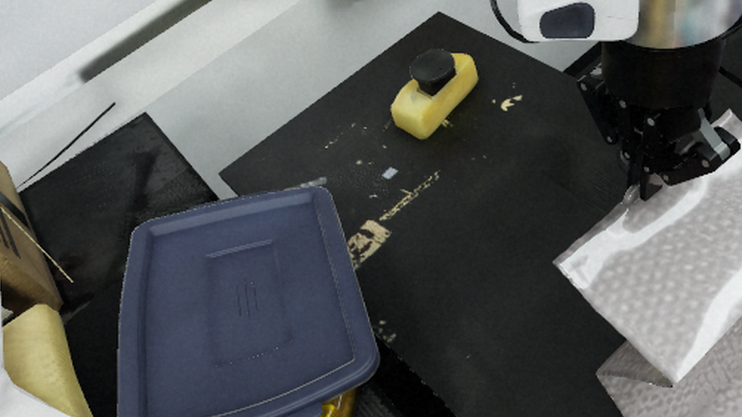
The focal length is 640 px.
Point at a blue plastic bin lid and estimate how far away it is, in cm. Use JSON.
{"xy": [262, 342], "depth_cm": 69.8}
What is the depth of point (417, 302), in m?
0.826
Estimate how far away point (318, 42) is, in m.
1.382
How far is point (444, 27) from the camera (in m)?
1.151
